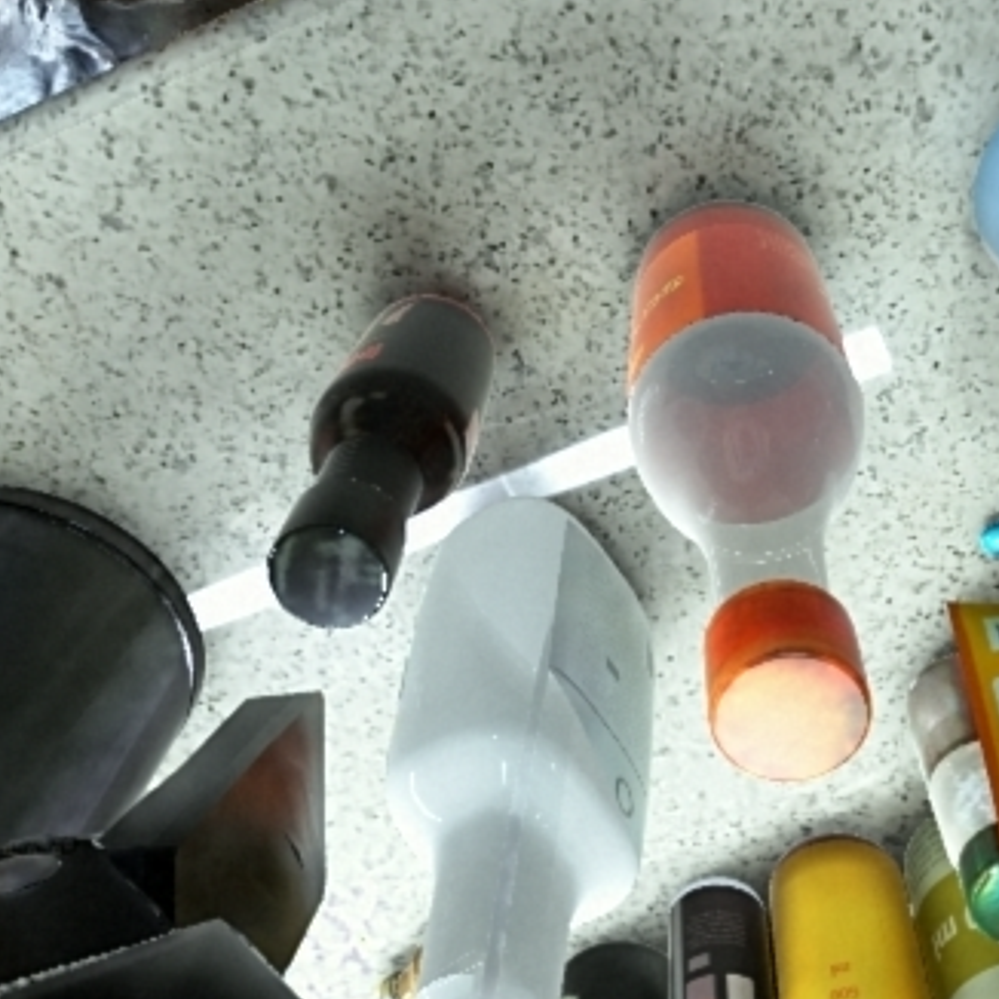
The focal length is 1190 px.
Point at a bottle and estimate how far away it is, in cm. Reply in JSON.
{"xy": [841, 936], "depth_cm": 49.6}
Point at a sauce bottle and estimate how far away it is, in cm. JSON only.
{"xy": [724, 357], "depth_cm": 30.6}
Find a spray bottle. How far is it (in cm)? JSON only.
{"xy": [507, 709], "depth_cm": 36.5}
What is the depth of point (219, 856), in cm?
9.1
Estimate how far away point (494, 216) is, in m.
0.436
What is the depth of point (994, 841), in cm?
41.8
